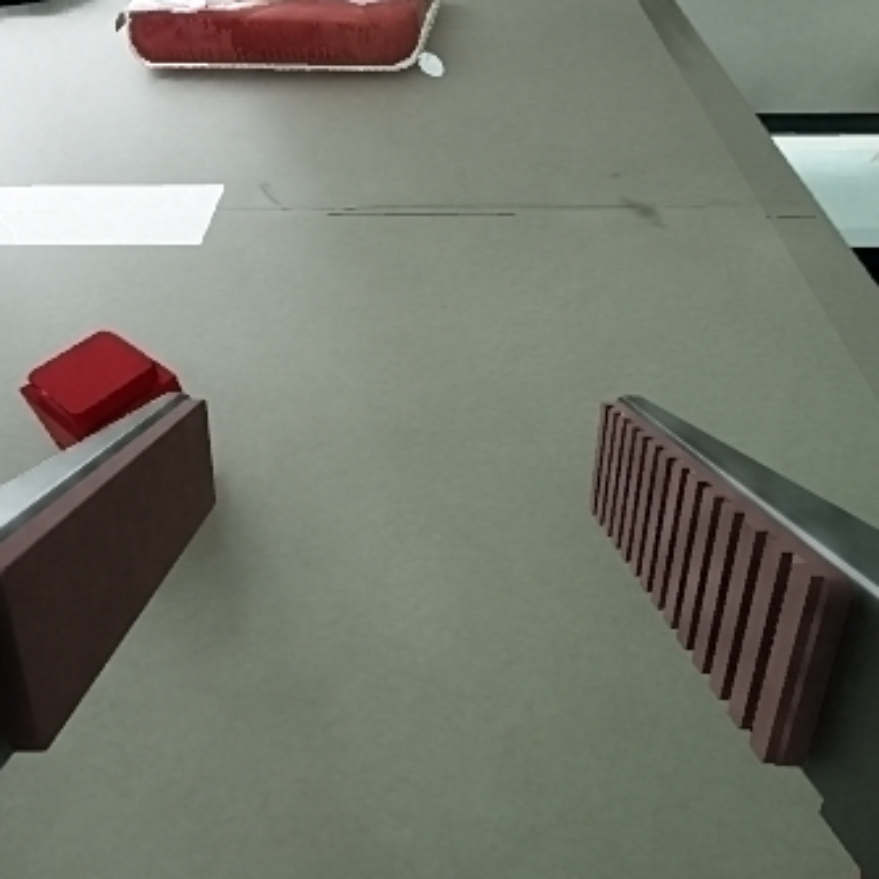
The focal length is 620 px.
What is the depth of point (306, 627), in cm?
17.0
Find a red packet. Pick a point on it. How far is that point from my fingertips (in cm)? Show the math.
Where the fingertips would meet: at (402, 441), depth ≈ 11.3 cm
Red packet: at (182, 3), depth ≈ 40.5 cm
Forward = object depth − fingertip depth = 40.5 − 11.3 = 29.2 cm
Right of the fingertips ≈ -13.4 cm
Down from the fingertips ≈ -28.9 cm
Distance = √(forward² + right² + down²) = √(29.2² + (-13.4)² + (-28.9)²) = 43.2 cm
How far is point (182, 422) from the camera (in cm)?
9.3
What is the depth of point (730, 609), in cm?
6.2
